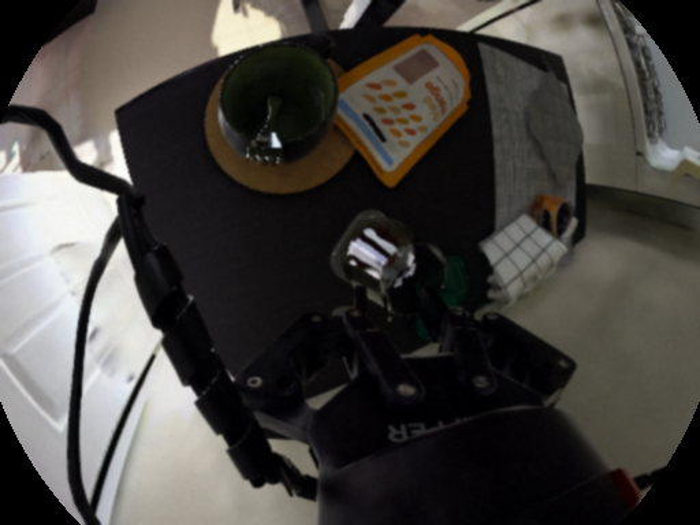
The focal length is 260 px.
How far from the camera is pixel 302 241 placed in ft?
1.013

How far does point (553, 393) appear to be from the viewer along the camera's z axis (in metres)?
0.072

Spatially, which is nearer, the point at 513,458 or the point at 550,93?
the point at 513,458

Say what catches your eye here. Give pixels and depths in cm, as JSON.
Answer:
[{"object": "gray woven placemat", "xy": [507, 85], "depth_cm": 32.4}, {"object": "gray quilted pot holder", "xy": [557, 149], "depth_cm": 38.4}, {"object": "orange snack pouch", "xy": [431, 97], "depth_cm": 26.1}, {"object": "white checked towel", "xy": [516, 270], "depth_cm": 35.4}, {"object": "orange can", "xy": [548, 205], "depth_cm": 37.3}]

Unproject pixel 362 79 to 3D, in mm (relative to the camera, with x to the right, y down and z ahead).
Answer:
(15, -213, 251)

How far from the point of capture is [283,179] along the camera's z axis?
0.272 meters

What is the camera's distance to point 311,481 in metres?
0.071

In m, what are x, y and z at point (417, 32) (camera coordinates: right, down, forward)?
(0.098, -0.334, 0.262)

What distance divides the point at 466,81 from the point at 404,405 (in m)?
0.365

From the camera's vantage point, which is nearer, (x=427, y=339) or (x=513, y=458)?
(x=513, y=458)

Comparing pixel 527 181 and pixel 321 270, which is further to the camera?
pixel 527 181

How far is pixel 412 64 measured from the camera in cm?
24.4

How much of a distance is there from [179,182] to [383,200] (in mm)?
252

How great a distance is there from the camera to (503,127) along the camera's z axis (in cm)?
34.4

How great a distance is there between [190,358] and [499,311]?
1.545 ft

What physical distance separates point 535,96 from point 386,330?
20.75 inches

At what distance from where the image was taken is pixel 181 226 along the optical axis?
25.9 centimetres

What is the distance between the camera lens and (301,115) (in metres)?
0.249
